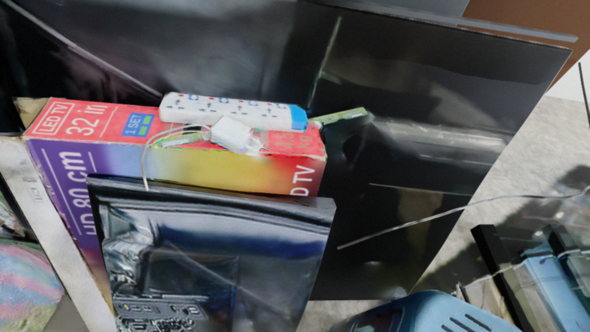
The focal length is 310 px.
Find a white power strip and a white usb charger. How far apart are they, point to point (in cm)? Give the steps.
White power strip: at (195, 113), depth: about 55.5 cm
White usb charger: at (237, 135), depth: about 52.2 cm
Difference in the image plane: about 9.2 cm
Depth difference = 55.5 - 52.2 = 3.3 cm
Straight-line distance = sqrt(difference in the image plane^2 + depth difference^2) = sqrt(9.2^2 + 3.3^2) = 9.8 cm
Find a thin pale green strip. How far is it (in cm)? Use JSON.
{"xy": [182, 139], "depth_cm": 53.2}
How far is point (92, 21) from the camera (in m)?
0.53
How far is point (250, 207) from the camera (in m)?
0.57
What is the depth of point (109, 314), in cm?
88.0
